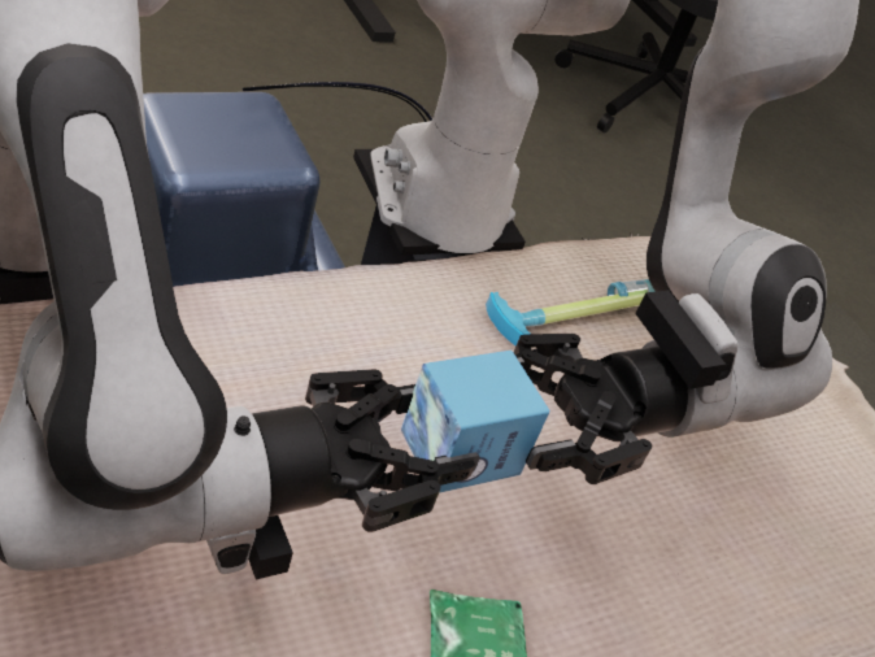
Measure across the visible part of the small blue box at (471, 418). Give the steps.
Physical span ≈ 12.3 cm
Endpoints: (402, 434), (545, 403)
Span in pixels = sqrt((545 - 402)^2 + (434 - 403)^2) = 146 px
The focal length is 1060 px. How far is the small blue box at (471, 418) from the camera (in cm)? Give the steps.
Depth = focal length * physical span / span in pixels = 1060 * 12.3 / 146 = 89.3 cm
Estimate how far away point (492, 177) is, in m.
1.277
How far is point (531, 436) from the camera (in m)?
0.838
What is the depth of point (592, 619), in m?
0.977
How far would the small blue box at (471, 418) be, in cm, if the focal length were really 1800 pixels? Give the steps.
Depth = focal length * physical span / span in pixels = 1800 * 12.3 / 146 = 151.6 cm
